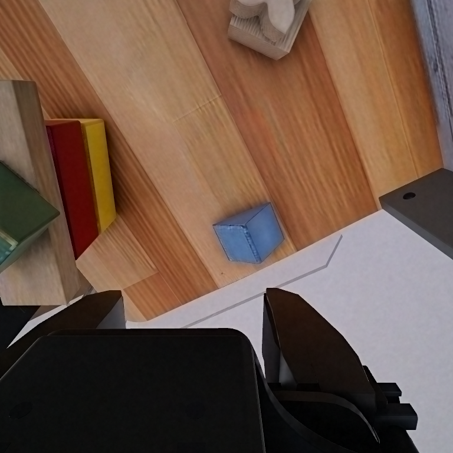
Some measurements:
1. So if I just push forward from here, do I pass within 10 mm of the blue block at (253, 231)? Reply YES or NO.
NO
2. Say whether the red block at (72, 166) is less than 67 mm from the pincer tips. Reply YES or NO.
NO
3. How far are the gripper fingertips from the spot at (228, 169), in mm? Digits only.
109
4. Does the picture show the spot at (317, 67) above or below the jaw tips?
above
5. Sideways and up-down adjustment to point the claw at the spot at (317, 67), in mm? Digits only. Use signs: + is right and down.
(60, -96)
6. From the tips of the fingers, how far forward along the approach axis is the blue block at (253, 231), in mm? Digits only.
88
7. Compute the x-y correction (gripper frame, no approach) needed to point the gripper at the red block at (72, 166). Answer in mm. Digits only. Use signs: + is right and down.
(-58, -47)
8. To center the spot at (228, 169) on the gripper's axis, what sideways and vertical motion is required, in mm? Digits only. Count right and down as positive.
(12, -40)
